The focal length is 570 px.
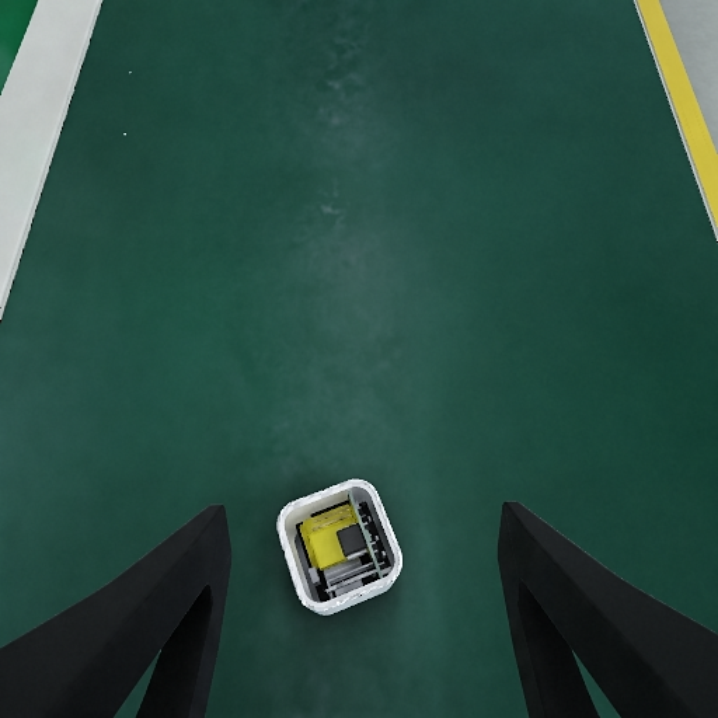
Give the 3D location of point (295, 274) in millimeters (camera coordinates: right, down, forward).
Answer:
(-31, -42, 280)

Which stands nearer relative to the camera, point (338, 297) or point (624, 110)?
point (338, 297)

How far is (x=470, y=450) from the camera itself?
241 mm

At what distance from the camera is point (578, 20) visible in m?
0.368

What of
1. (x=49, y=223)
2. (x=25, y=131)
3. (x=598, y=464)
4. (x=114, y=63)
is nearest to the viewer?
(x=598, y=464)

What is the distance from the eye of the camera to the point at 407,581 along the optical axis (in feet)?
0.714

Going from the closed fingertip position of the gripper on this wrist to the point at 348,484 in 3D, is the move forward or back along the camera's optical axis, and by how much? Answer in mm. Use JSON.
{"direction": "forward", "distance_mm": 82}

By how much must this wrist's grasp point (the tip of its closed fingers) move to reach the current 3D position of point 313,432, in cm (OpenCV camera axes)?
(-2.1, -0.2, 13.2)

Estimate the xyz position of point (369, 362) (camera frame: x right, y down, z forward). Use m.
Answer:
(0.005, 0.002, 0.259)

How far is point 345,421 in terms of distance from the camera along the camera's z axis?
0.808 ft

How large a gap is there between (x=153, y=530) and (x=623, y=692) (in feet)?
0.655

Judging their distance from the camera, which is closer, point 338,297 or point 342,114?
point 338,297

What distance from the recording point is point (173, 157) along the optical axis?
314 millimetres

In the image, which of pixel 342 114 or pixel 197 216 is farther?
pixel 342 114

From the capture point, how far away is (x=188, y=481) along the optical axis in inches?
9.22

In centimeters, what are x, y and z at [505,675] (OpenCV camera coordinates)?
(5.3, 11.4, 20.4)

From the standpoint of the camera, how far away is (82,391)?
25.2 cm

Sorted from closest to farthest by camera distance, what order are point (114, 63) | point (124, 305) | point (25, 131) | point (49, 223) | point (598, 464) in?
point (598, 464)
point (124, 305)
point (49, 223)
point (25, 131)
point (114, 63)

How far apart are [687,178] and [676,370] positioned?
0.120m

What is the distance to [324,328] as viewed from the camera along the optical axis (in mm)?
266

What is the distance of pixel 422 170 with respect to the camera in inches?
12.22

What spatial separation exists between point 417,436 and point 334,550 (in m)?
0.068

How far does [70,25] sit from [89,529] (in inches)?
12.61

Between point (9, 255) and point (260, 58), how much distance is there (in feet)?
0.618

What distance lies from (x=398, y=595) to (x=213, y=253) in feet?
0.596

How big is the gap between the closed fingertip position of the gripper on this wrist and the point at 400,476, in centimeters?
12.5

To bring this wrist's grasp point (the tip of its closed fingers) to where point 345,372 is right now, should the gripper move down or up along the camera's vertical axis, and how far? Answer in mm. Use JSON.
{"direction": "up", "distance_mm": 27}
